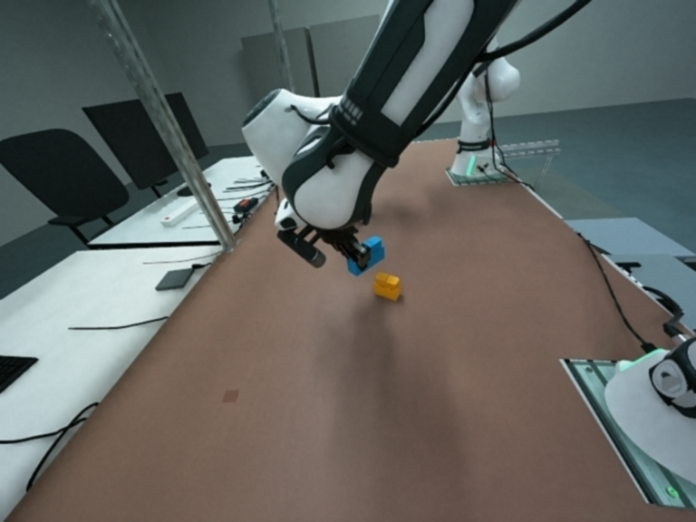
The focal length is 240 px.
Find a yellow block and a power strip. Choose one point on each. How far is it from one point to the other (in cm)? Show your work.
Yellow block: pixel (386, 284), depth ≈ 59.3 cm
Power strip: pixel (191, 207), depth ≈ 120.0 cm
Gap in the image plane ≈ 95.1 cm
Depth gap = 120.0 - 59.3 = 60.7 cm
Total distance = √(gap in the image plane² + depth gap²) = √(95.1² + 60.7²) = 112.8 cm
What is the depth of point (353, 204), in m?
0.241
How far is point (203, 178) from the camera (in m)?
0.743
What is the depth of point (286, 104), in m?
0.278
